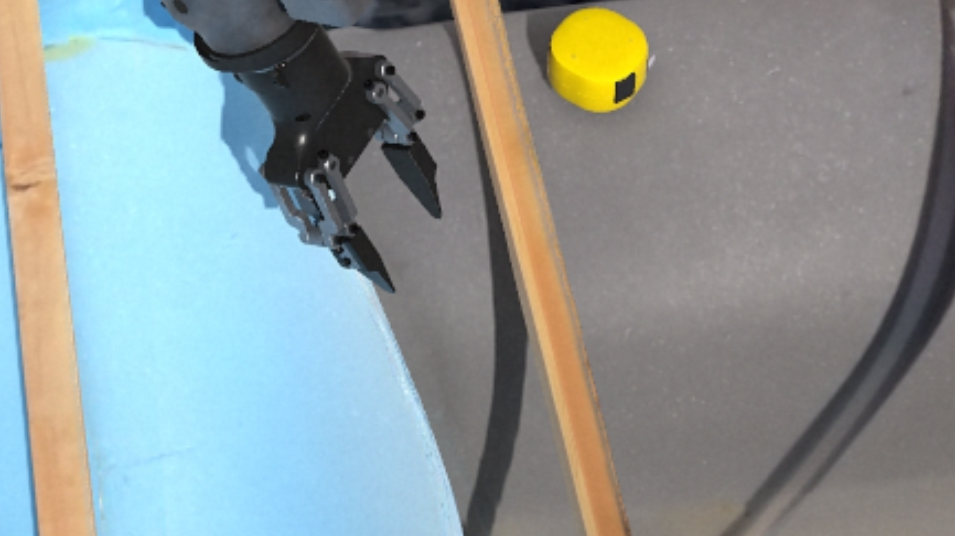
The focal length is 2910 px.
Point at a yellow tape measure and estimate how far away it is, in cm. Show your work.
Location: (596, 60)
Endpoints: (553, 34), (641, 84)
Size in the image = √((641 - 553)² + (84 - 34)²) = 101 px
Real size ≈ 6.6 cm
Depth = focal length · real size / size in the image = 2910 · 6.6 / 101 = 190.2 cm
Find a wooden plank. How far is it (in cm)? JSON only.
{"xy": [499, 122], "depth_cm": 183.0}
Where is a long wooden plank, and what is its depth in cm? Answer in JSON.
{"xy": [54, 400], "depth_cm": 156.0}
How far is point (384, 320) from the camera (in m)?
1.84
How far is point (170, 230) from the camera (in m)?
1.66
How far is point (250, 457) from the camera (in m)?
1.58
